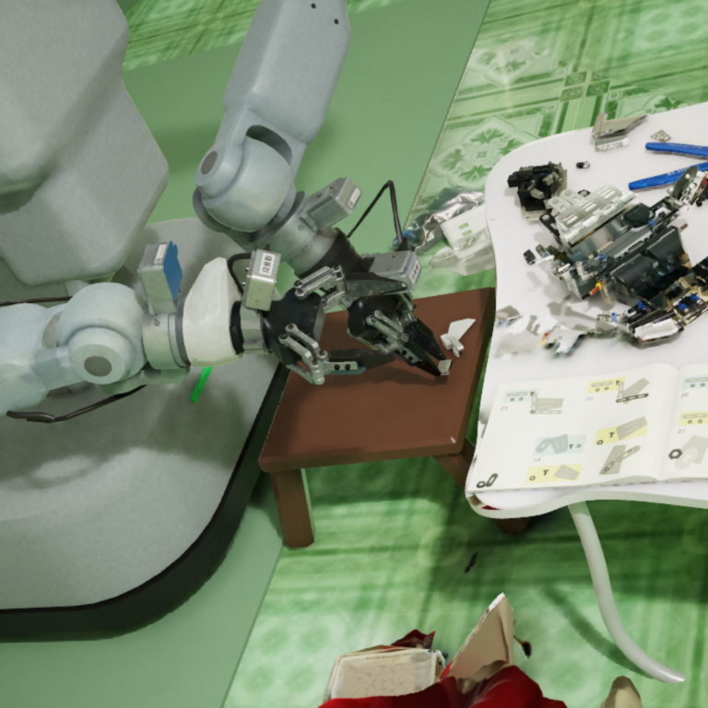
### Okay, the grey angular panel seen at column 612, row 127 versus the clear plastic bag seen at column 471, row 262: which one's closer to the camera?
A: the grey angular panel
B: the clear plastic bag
A

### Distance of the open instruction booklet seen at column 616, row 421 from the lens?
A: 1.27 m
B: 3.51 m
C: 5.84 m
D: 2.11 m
A

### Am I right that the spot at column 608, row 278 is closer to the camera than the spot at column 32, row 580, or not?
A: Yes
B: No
A

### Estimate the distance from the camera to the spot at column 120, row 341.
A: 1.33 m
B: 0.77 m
A

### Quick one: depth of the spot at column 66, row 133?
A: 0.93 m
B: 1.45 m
B

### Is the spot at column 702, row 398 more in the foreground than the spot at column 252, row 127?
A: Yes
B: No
A

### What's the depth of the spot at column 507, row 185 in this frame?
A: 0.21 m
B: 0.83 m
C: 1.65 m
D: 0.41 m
C

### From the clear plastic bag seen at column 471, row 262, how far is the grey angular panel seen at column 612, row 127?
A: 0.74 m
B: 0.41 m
B

